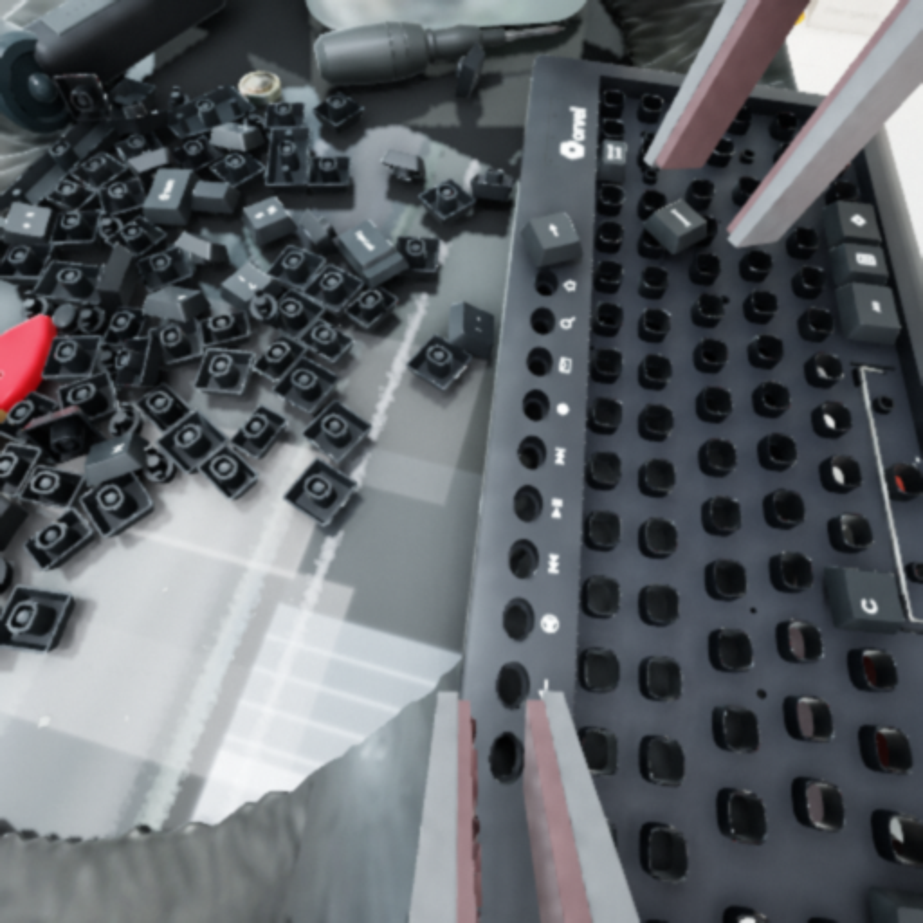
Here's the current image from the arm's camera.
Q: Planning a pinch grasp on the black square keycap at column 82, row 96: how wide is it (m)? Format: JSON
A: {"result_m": 0.018}
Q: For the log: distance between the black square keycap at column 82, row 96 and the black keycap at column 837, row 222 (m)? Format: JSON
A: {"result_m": 0.319}
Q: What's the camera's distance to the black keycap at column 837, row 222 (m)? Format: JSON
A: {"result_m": 0.213}
